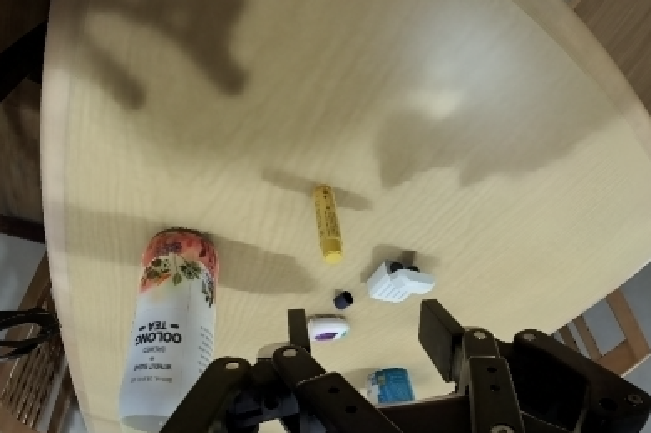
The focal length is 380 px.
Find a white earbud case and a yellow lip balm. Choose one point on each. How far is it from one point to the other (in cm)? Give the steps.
White earbud case: at (389, 286), depth ≈ 35.7 cm
Yellow lip balm: at (330, 246), depth ≈ 24.3 cm
Offset across the image ≈ 7.3 cm
Depth offset = 35.7 − 24.3 = 11.4 cm
Straight-line distance = √(offset across the image² + depth offset²) = √(7.3² + 11.4²) = 13.5 cm
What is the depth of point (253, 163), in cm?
25.9
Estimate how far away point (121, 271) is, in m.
0.344
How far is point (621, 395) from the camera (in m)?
0.077
